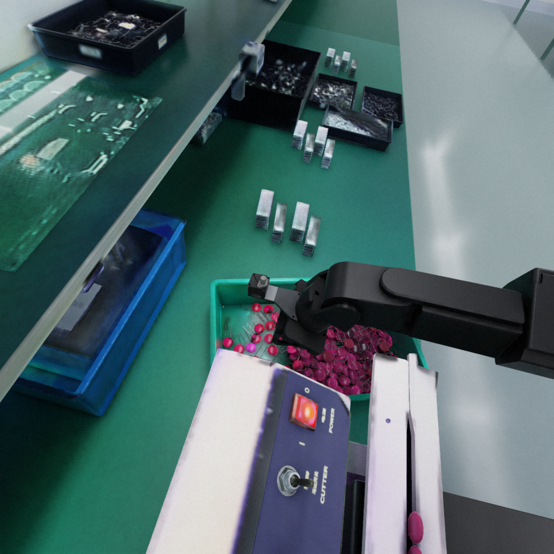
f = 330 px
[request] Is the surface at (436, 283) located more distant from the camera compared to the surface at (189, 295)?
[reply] no
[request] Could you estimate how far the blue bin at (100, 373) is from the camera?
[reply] It's 46.3 cm away.
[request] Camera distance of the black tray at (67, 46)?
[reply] I'd say 52.2 cm.
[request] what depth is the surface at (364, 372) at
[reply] It's roughly 59.9 cm from the lens.
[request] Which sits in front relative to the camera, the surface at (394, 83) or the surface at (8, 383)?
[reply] The surface at (8, 383) is nearer.
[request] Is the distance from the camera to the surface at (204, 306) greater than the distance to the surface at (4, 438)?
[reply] yes
